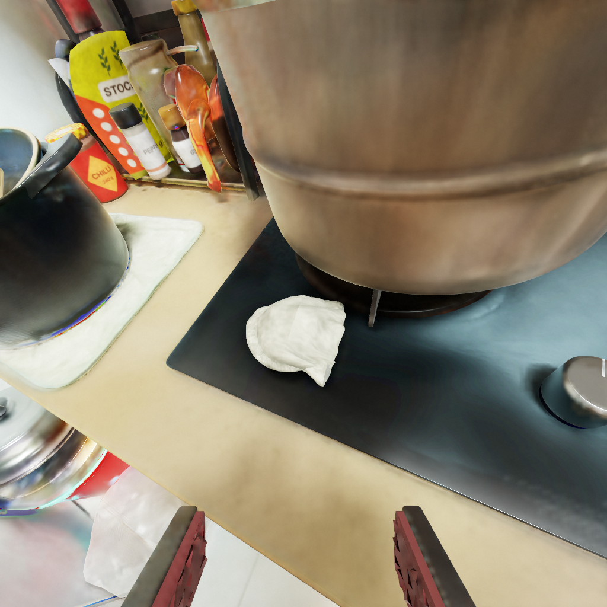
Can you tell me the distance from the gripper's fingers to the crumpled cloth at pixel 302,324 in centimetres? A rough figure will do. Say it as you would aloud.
fifteen centimetres
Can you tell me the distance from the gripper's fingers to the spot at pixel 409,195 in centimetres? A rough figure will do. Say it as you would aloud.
thirteen centimetres
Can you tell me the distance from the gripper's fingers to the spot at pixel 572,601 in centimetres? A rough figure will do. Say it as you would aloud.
eighteen centimetres
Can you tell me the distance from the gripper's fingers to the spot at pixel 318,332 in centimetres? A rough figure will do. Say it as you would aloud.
fifteen centimetres
